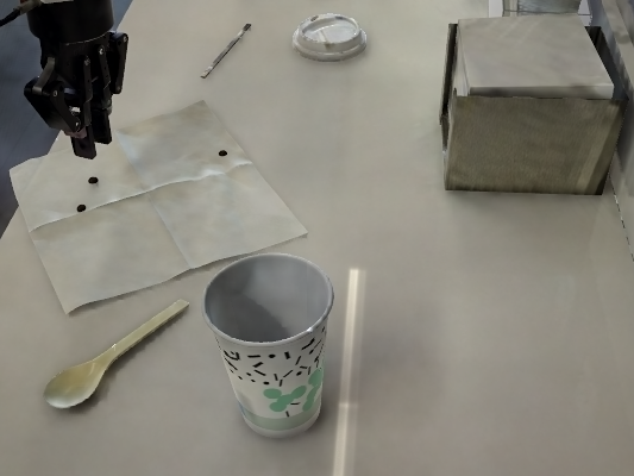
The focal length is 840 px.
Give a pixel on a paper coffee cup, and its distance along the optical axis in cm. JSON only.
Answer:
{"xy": [264, 321], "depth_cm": 63.6}

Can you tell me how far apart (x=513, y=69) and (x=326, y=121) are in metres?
0.23

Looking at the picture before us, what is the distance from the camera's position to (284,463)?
607 millimetres

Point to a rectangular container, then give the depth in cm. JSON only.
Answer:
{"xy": [509, 145], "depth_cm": 80.0}

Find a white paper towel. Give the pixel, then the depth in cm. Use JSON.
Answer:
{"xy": [175, 218], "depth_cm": 80.7}

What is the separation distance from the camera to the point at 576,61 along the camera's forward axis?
0.79 meters

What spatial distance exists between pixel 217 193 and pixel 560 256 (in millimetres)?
337

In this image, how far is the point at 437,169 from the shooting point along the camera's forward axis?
2.850 feet

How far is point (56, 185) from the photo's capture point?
2.804ft

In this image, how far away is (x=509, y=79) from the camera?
0.77 metres

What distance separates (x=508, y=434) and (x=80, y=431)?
32.1 centimetres

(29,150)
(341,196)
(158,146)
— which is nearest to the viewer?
(341,196)

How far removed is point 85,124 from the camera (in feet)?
2.54

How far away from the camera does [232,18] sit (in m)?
1.13

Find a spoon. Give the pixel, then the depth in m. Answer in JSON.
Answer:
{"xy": [67, 392], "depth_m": 0.654}

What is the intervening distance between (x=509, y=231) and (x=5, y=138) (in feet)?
6.51

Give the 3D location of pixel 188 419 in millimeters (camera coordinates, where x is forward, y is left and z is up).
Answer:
(637, 98, -138)

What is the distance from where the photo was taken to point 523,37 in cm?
82.4

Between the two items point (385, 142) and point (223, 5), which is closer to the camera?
point (385, 142)

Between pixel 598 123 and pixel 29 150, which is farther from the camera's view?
pixel 29 150

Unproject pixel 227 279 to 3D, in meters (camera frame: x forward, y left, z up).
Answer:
(0.598, 0.064, -0.029)
